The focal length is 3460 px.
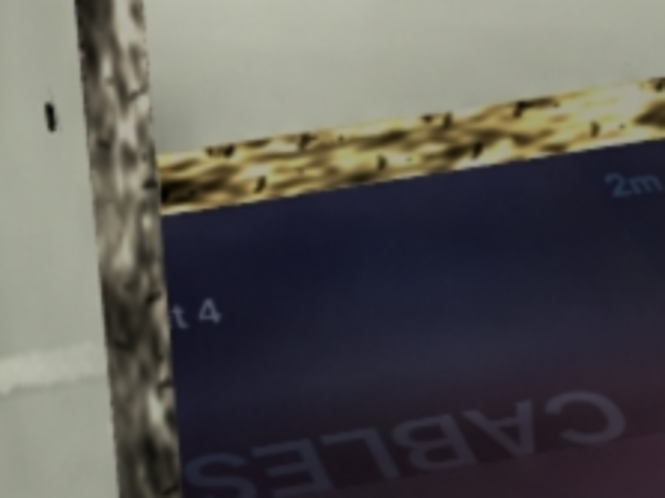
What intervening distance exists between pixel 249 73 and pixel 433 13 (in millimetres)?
44

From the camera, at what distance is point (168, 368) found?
25.49 inches

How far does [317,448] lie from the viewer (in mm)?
773

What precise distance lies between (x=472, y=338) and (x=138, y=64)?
8.34 inches

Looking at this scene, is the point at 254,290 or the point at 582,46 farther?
the point at 254,290

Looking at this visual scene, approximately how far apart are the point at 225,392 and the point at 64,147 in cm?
15.2

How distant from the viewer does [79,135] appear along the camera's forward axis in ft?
2.08

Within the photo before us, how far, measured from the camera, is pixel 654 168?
2.900ft

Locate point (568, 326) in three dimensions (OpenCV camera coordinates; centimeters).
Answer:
(5.5, 1.8, 81.6)

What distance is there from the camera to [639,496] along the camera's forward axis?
0.78 meters

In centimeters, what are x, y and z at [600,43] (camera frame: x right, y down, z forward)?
(5.1, -3.9, 66.4)

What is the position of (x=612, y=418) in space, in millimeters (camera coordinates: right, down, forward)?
(63, 38, 779)

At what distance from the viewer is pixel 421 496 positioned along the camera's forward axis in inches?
30.12

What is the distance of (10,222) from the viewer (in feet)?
2.48

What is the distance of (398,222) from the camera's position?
0.86 meters

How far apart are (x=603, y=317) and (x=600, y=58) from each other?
17.0cm

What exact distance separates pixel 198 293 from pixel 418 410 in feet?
0.25

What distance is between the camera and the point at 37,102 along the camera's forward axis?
68.2cm
